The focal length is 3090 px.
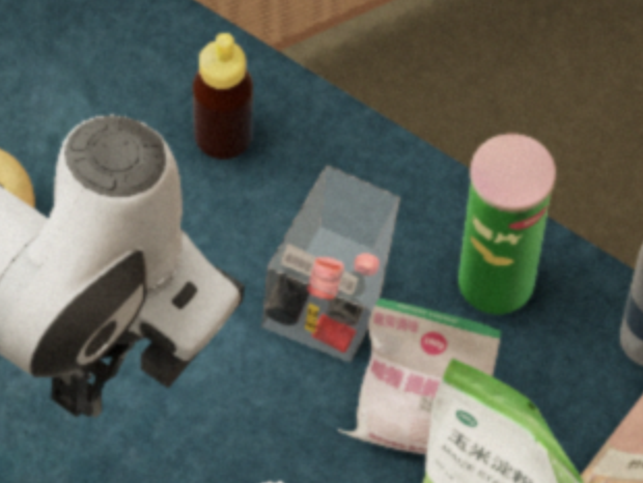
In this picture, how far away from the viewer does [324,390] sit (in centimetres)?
271.4

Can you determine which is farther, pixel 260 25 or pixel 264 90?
pixel 260 25

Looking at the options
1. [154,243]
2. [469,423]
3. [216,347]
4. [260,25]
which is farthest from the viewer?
[260,25]

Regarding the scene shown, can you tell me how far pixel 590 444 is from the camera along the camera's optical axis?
8.840 ft

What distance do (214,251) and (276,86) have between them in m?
0.18

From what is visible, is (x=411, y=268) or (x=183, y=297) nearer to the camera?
(x=183, y=297)

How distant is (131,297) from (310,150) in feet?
2.43

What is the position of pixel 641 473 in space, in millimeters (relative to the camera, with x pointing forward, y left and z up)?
(2648, -275, -199)

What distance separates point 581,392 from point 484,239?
181 millimetres

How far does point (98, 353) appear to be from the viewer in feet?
6.95

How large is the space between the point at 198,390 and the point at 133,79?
32.3 cm

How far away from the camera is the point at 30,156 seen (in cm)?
281.7

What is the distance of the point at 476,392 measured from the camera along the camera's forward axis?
2.54m

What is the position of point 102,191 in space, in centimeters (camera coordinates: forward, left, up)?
(206.6, 14.6, 3.3)

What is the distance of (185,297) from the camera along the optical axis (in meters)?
2.19

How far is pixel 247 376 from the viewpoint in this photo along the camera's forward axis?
271.9 centimetres

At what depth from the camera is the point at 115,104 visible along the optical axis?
9.332ft
